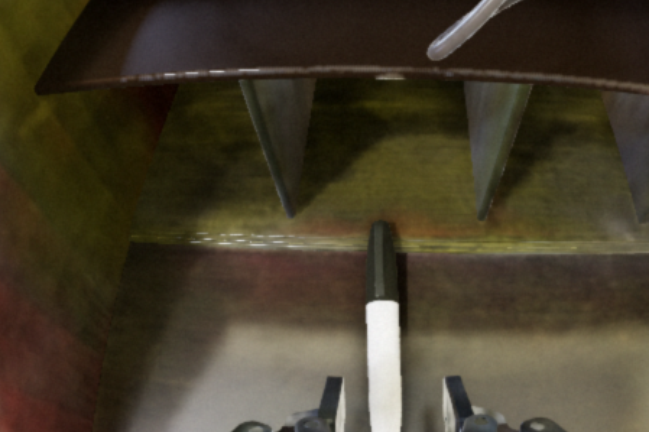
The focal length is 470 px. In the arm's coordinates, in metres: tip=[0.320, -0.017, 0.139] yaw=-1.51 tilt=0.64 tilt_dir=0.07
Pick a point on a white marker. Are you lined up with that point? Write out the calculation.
White marker: pixel (380, 354)
Going straight down, the gripper lands at: (392, 403)
Gap right in the picture ≈ -0.006 m
Gap up in the picture ≈ 0.026 m
Picture right, in the arm's axes = (cos(yaw), sin(yaw)) = (cos(-1.51), sin(-1.51)) = (0.061, -0.998)
Picture up, in the arm's axes = (-sin(yaw), cos(yaw)) = (0.998, 0.061)
Move = gap right · picture right + gap up · picture up = -0.006 · (0.061, -0.998) + 0.026 · (0.998, 0.061) = (0.026, 0.008) m
New position = tip + move = (0.320, -0.017) + (0.026, 0.008) = (0.346, -0.009) m
Length of the move = √(0.026² + 0.008²) = 0.027 m
Lined up (within 0.02 m)? 0.027 ≥ 0.02, so no
